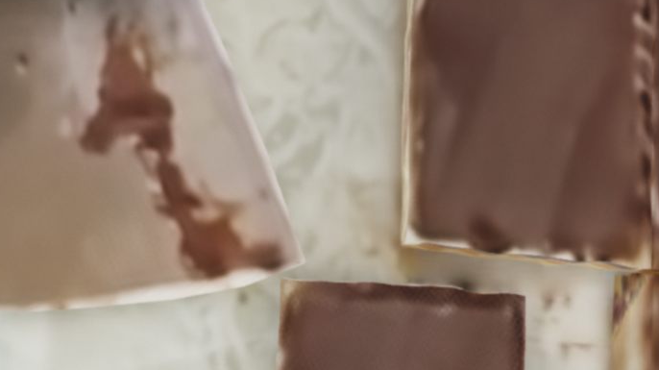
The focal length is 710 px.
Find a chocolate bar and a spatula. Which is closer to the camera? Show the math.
Chocolate bar: at (532, 61), depth ≈ 16.2 cm
Spatula: at (35, 5), depth ≈ 18.6 cm
Depths: 16.2 < 18.6
Answer: chocolate bar
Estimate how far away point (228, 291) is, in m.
0.181
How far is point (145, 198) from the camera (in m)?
0.180
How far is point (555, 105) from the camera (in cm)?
16.1
